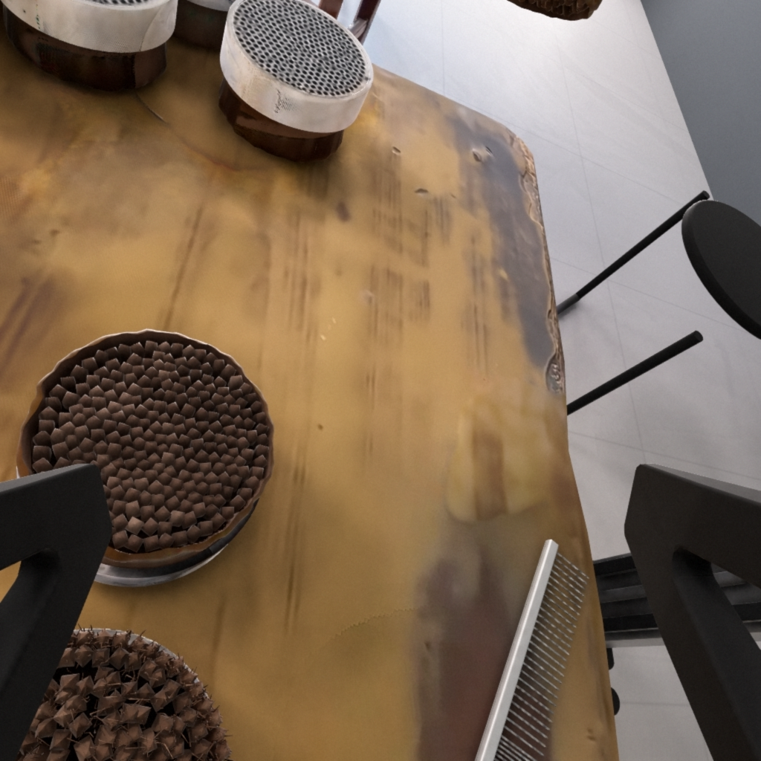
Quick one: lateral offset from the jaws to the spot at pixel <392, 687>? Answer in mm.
right: 7

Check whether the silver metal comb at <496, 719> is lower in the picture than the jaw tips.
yes

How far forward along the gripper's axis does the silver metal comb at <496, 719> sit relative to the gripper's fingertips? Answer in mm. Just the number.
77

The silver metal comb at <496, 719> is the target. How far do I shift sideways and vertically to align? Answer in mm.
right: 50, then down: 162

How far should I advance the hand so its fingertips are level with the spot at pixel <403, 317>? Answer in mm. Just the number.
222

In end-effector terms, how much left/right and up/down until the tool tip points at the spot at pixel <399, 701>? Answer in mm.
right: 10, then down: 148

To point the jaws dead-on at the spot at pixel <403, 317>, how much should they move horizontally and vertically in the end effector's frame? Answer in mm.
right: 16, then down: 31

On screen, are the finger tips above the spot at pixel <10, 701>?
yes

